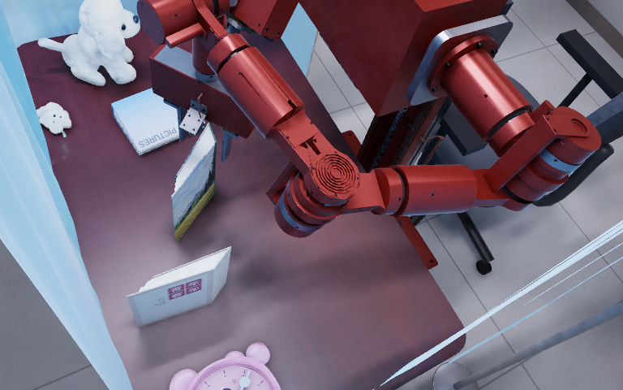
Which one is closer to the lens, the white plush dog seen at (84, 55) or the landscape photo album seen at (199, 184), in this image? The landscape photo album, it seems.
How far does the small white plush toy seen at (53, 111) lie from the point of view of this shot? It's roughly 107.5 cm from the lens.
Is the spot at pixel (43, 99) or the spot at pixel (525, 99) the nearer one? The closer one is the spot at pixel (525, 99).
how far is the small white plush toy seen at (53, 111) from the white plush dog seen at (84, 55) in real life About 13.8 cm, straight-line.
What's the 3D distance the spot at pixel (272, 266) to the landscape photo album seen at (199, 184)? Roughly 21.3 cm.
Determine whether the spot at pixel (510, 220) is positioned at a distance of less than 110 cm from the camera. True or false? False
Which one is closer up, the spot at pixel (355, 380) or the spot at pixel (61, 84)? The nearer one is the spot at pixel (355, 380).
